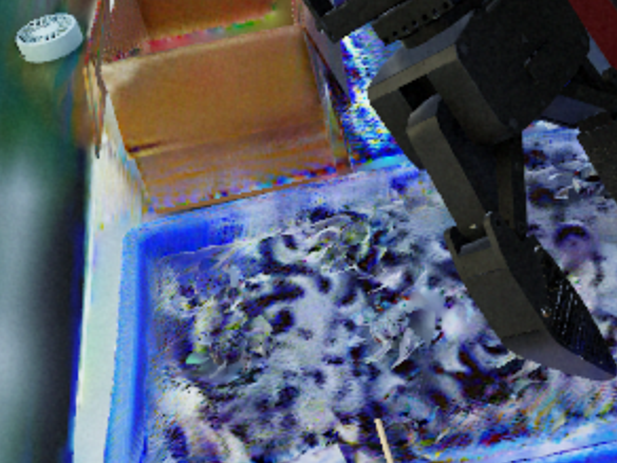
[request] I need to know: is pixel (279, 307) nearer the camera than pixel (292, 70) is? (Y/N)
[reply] Y
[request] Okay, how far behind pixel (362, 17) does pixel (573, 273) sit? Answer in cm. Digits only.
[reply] 17
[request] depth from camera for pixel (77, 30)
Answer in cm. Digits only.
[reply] 123
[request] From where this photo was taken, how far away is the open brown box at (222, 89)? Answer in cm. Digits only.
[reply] 86
